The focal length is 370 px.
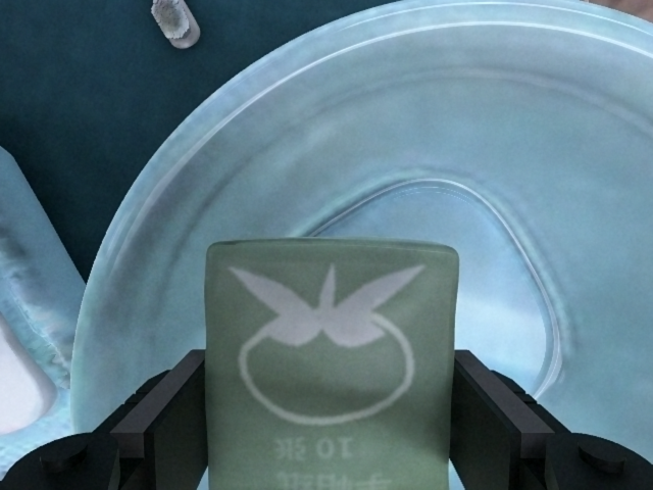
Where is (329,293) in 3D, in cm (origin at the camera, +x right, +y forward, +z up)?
(0.1, 7.6, -1.0)

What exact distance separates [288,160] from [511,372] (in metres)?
0.169

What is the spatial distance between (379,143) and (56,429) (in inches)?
8.07

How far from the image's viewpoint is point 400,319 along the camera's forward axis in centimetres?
7.6

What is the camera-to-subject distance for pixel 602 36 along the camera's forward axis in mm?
103

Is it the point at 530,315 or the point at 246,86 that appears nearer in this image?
the point at 246,86

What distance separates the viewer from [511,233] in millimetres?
202

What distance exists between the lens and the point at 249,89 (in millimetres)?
105

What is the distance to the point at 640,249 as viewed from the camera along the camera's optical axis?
15.9 cm

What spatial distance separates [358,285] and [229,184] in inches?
2.86

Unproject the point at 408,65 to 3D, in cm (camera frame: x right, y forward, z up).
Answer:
(2.6, 11.5, 5.6)

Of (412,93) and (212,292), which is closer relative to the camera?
(212,292)

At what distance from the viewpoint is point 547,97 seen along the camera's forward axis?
0.420 ft

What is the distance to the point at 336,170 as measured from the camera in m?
0.175

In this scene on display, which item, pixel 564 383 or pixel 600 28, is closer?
pixel 600 28

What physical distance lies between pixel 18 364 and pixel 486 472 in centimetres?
18.2

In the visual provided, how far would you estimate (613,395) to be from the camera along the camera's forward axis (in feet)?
0.604
